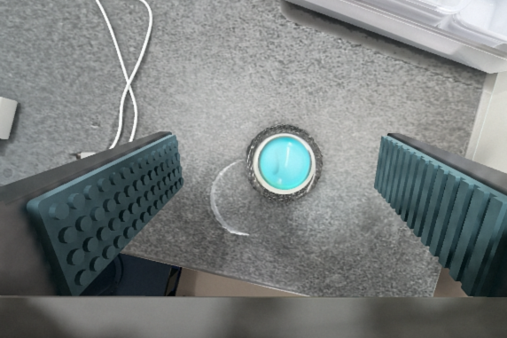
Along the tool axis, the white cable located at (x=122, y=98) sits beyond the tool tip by 18.5 centimetres.
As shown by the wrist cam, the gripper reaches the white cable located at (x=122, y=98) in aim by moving up.
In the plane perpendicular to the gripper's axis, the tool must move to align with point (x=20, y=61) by 29.4 centimetres to the left and 5.2 centimetres up.
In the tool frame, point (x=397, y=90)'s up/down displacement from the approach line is 2.1 centimetres up.
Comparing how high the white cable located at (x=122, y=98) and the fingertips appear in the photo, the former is higher.
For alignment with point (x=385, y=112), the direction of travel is right.
